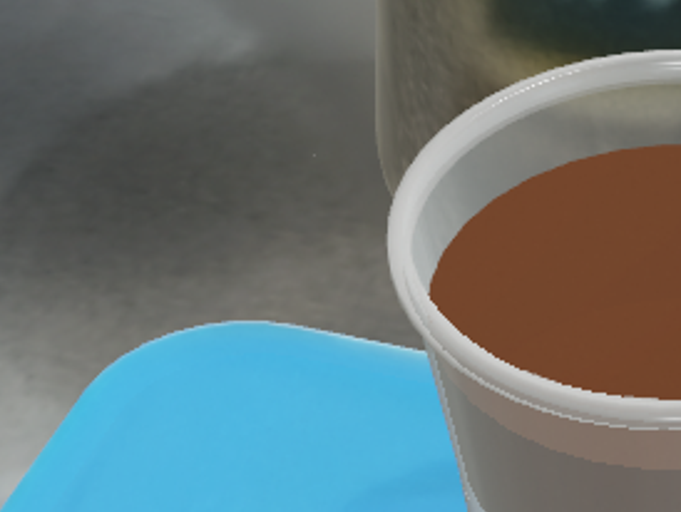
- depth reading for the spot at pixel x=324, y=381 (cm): 58
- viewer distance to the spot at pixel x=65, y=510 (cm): 57
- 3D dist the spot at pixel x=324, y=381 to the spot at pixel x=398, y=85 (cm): 7
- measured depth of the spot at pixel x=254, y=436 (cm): 58
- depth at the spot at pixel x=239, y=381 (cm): 58
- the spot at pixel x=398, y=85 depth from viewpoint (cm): 65
